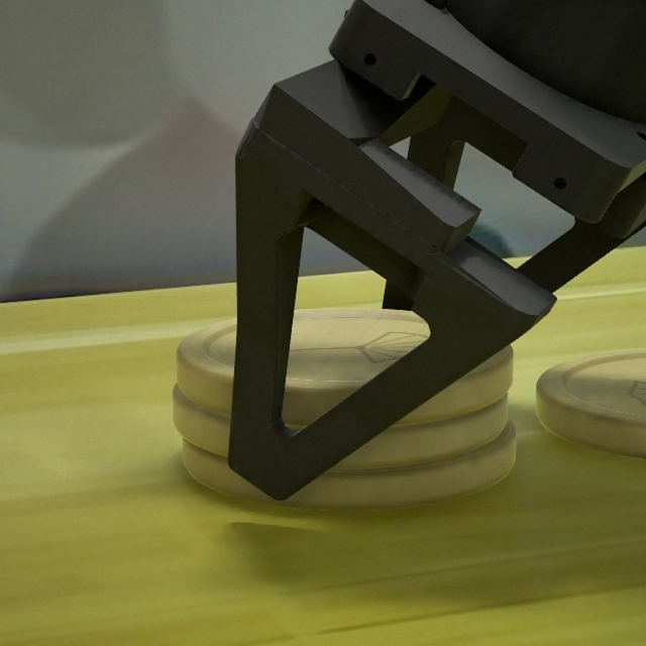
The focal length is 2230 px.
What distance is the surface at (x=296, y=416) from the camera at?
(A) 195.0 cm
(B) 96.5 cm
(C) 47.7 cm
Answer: (C) 47.7 cm
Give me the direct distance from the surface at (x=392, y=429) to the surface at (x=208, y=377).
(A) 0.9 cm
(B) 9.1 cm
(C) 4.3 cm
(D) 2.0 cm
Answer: (C) 4.3 cm
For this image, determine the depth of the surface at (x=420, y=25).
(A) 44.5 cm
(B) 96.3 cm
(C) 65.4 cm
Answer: (A) 44.5 cm
